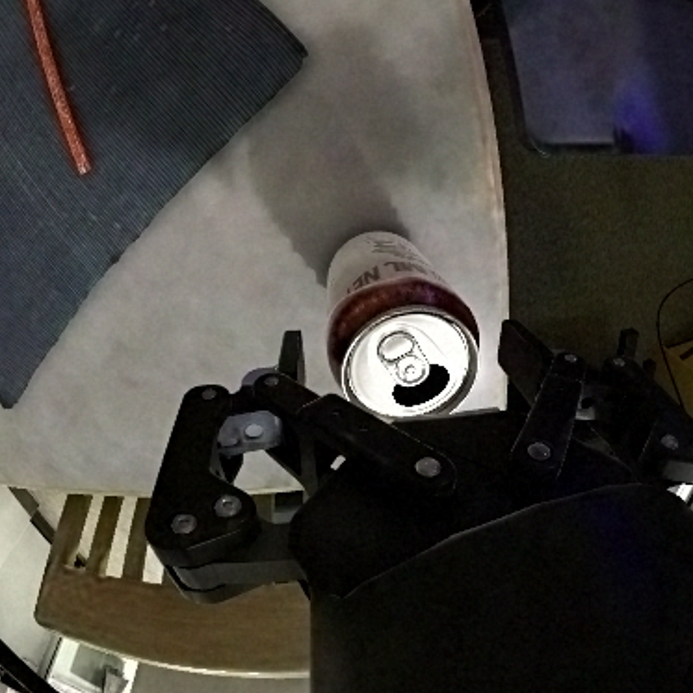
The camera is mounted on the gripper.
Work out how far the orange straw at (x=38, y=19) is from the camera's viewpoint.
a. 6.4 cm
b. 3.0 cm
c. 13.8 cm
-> c
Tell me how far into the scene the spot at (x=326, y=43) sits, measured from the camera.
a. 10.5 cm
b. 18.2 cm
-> b
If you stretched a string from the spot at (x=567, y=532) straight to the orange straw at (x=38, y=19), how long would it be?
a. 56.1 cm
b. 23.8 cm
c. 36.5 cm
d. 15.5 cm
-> c
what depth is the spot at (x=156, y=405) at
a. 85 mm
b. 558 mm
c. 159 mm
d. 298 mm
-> d
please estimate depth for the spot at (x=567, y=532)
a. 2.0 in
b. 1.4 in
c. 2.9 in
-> b
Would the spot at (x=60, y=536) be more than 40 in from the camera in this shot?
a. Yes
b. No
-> b
